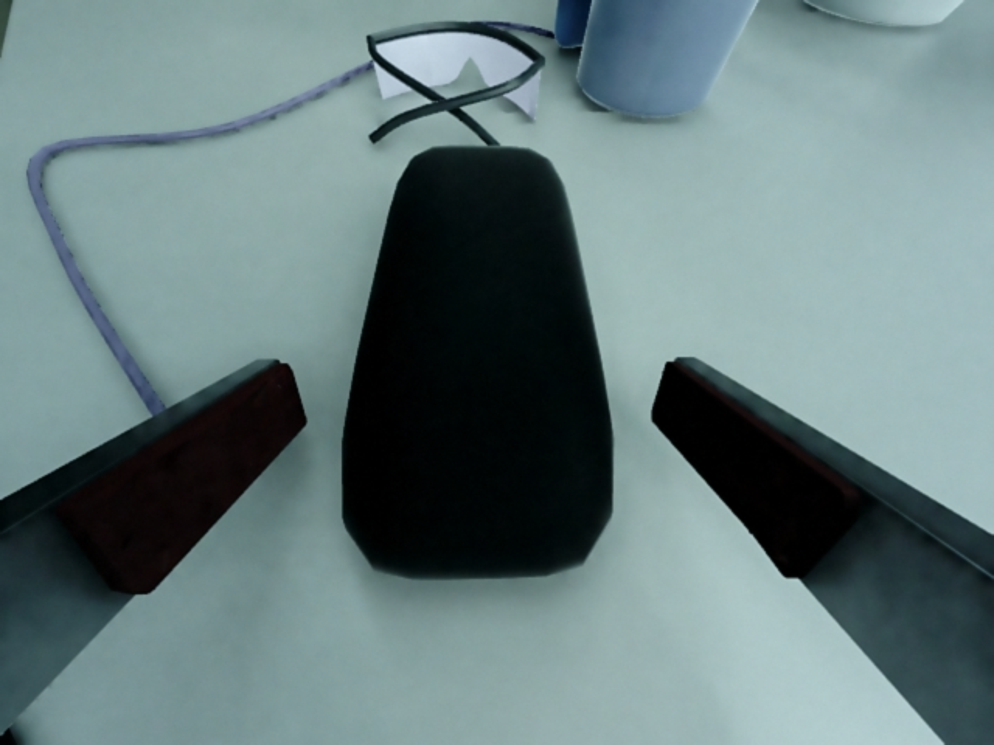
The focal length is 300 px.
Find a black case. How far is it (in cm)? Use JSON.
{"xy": [502, 363], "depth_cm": 5.5}
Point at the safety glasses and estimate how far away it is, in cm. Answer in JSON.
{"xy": [403, 64], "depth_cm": 15.9}
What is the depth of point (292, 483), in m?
0.077
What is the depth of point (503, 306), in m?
0.061
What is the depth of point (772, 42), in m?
0.216
